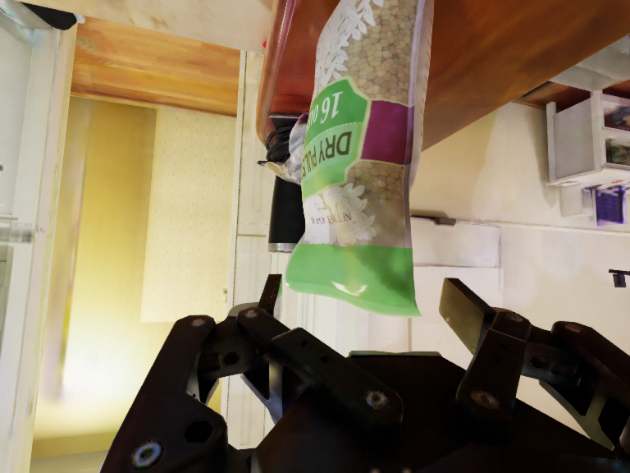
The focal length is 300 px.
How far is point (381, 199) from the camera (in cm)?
14.8
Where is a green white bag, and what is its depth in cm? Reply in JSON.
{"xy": [367, 265], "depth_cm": 15.5}
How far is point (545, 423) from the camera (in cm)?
7.4
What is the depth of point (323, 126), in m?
0.170
